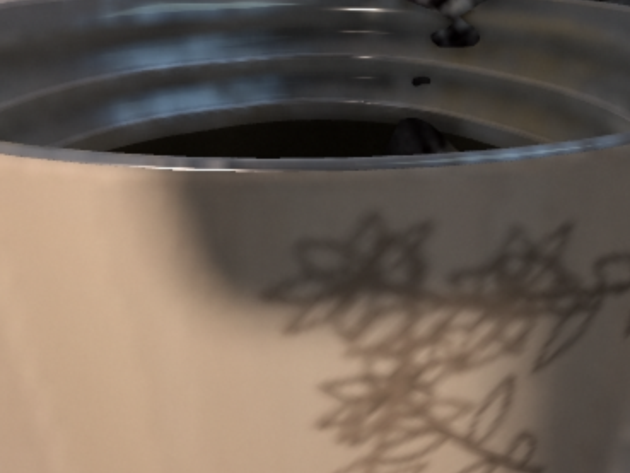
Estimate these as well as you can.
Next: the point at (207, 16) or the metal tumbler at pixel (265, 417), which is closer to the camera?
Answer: the metal tumbler at pixel (265, 417)
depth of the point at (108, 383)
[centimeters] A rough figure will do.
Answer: 4cm
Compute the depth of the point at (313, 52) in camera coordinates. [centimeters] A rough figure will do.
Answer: 11cm
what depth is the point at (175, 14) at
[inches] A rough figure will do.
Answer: 4in
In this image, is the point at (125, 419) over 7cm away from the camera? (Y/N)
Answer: N
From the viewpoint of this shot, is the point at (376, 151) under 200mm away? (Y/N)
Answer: Y
